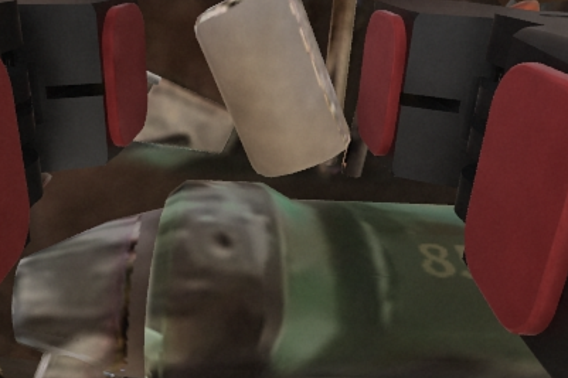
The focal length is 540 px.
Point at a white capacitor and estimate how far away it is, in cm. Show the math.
Position in the image: (241, 53)
Edges: (225, 101), (322, 60)
Apparent span = sqrt((322 - 225)^2 + (101 - 60)^2) = 105 px
True span ≈ 3.0 cm
Depth = focal length * true span / apparent span = 540 * 3.0 / 105 = 15.4 cm
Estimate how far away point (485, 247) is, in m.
0.082
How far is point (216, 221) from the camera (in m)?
0.137
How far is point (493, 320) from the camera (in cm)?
13.8
